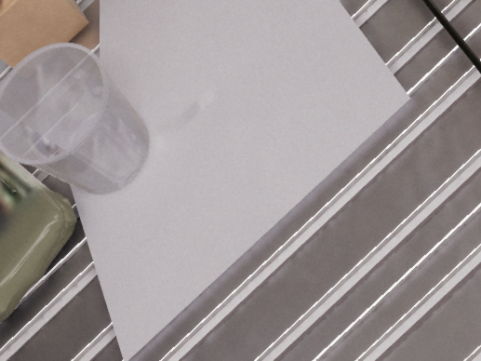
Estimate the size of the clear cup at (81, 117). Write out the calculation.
Actual size ≈ 9.4 cm
Endpoints: (2, 82), (148, 147)
Apparent size = √((148 − 2)² + (147 − 82)²) = 160 px
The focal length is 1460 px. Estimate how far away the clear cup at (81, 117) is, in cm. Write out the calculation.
Depth = focal length × actual size ÷ apparent size = 1460 × 9.4 ÷ 160 = 85.8 cm
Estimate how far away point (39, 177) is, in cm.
91.1
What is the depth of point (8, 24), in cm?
90.0
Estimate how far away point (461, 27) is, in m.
0.81
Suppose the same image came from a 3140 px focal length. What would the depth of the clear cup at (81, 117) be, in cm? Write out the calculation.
Depth = focal length × actual size ÷ apparent size = 3140 × 9.4 ÷ 160 = 184.5 cm
